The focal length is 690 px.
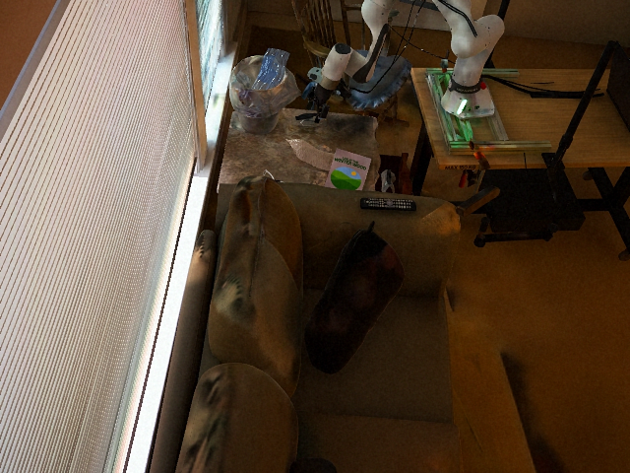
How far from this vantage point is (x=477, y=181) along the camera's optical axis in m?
2.789

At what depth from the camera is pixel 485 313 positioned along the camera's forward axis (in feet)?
10.263

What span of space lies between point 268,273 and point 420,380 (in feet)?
2.292

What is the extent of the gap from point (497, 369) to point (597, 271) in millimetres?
801

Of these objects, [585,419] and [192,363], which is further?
[585,419]

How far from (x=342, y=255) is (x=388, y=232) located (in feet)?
0.755

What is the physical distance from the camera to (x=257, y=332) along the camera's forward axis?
6.727 feet

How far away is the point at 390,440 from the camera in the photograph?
2266 mm

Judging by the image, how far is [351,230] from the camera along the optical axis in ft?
8.233

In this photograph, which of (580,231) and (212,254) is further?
(580,231)

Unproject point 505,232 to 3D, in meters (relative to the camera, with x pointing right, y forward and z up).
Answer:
(0.913, 3.284, 0.021)

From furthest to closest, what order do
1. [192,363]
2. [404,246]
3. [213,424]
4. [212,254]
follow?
[404,246] > [212,254] > [192,363] > [213,424]

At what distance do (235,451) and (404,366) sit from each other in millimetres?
854

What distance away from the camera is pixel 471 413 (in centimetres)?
282.3

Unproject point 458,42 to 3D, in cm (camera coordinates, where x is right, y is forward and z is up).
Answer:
(53.0, 253.5, 71.6)

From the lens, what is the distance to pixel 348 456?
221.5cm

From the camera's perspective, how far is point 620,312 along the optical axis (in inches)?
125.50
